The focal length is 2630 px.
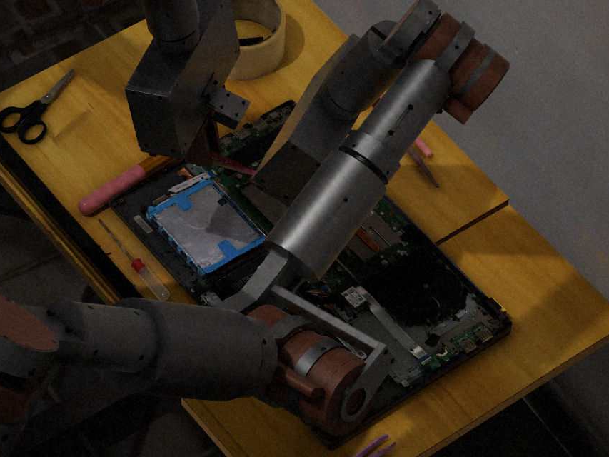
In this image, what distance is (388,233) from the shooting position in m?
2.56

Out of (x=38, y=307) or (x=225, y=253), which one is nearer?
(x=38, y=307)

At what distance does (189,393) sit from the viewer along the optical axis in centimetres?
202.4

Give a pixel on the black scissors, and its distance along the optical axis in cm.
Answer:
(39, 107), 266.7 cm

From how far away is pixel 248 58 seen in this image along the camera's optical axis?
8.778ft

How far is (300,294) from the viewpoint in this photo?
250.4 cm

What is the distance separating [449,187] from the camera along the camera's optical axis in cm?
261.5

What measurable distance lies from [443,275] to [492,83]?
0.33 meters

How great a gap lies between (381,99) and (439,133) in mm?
427

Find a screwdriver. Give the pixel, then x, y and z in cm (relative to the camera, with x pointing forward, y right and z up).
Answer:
[153,283], at (251.9, -14.4, -5.3)

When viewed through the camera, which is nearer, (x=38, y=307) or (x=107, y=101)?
(x=38, y=307)

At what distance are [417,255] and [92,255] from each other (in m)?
0.31

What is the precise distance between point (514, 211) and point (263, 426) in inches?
14.07

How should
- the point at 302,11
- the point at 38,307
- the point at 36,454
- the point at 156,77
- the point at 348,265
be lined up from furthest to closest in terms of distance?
the point at 36,454, the point at 302,11, the point at 348,265, the point at 156,77, the point at 38,307

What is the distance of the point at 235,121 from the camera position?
2.44 m

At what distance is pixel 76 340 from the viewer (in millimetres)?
1896

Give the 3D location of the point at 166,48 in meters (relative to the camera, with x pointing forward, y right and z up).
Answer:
(2.383, -0.125, 0.163)

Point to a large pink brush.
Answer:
(109,193)

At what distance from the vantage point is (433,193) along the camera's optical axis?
2609mm

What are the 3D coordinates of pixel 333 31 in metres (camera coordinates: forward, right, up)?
(2.747, 0.031, 0.205)

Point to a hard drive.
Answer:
(198, 223)
